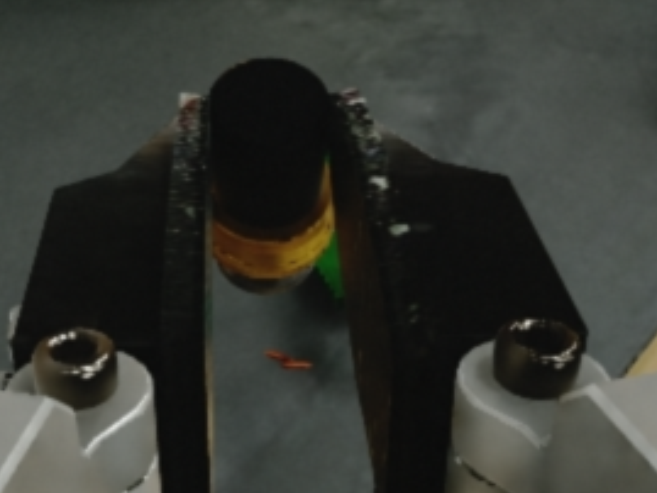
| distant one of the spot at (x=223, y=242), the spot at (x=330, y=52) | the spot at (x=330, y=52) |
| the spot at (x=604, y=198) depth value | 32.0 centimeters |
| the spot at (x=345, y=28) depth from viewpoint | 34.8 centimeters |
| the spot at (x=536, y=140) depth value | 33.0 centimeters |
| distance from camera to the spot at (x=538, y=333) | 7.6 centimeters |
